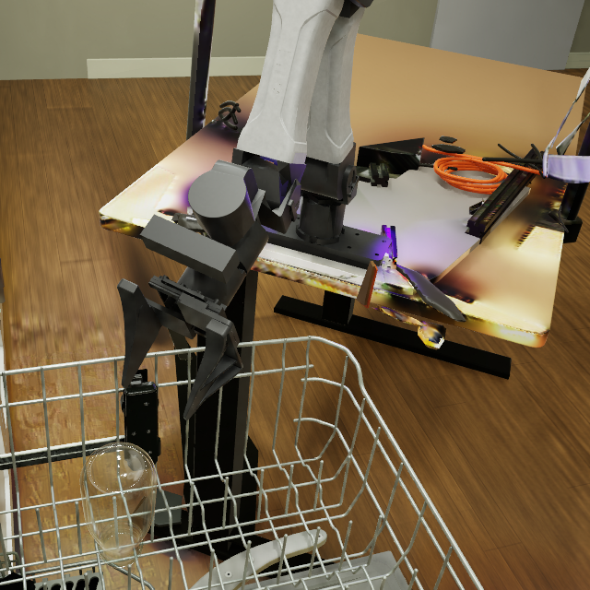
(1) The spot at (x=219, y=273) is how far from the camera (centimeters)? Return JSON.
Solution: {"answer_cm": 71.6}
(2) Which of the two, the spot at (x=429, y=327) or the clear glass container at pixel (x=126, y=513), is further from the camera? Return JSON.
Solution: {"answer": "spot at (x=429, y=327)"}
(3) Could you check which is nearer to the camera, the spot at (x=530, y=551) or the dishwasher rack at pixel (x=284, y=547)? Return JSON.
Solution: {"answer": "dishwasher rack at pixel (x=284, y=547)"}
